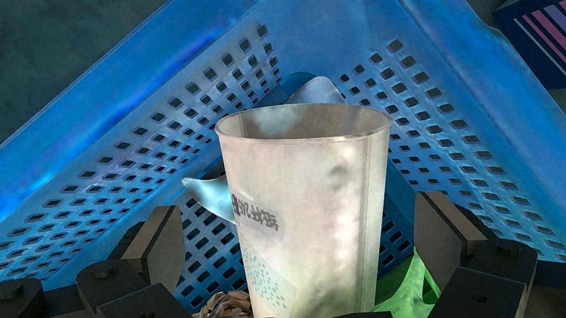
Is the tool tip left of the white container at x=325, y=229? Yes.
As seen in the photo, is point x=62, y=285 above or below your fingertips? Below.
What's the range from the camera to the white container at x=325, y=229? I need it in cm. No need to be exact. 16 cm.
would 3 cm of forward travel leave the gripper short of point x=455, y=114 No.
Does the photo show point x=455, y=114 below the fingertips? No.
